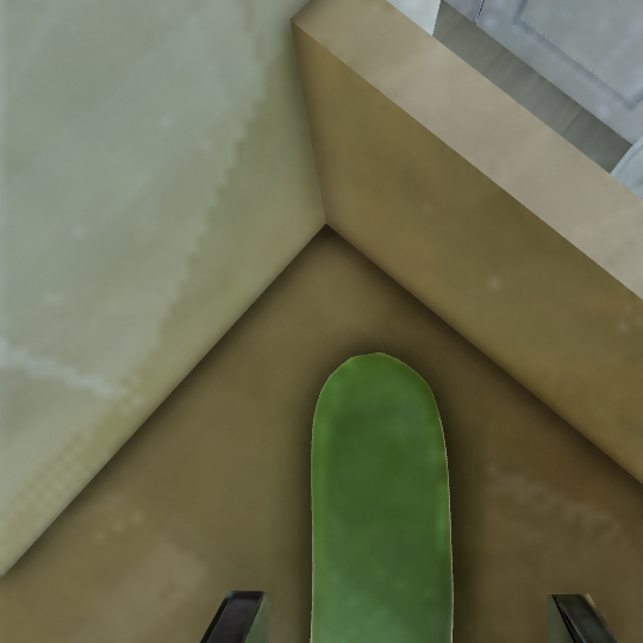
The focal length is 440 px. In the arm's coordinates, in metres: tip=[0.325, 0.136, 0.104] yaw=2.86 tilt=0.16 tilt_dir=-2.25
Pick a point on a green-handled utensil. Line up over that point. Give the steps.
Green-handled utensil: pixel (392, 570)
Where the gripper would land: (395, 589)
Offset right in the picture ≈ -0.001 m
Offset up in the picture ≈ 0.004 m
Picture right, in the arm's axes = (cos(yaw), sin(yaw)) = (cos(2.86), sin(2.86)) = (-0.961, 0.278)
Picture up, in the arm's axes = (-sin(yaw), cos(yaw)) = (-0.278, -0.961)
Move = offset right × picture right + offset up × picture up = -0.001 × (-0.961, 0.278) + 0.004 × (-0.278, -0.961) = (0.000, -0.004) m
Target = tip + move = (0.325, 0.136) + (0.000, -0.004) = (0.325, 0.132) m
Distance to move = √(0.000² + (-0.004)²) = 0.004 m
Lined up already (within 0.02 m)? 0.004 < 0.02, so yes
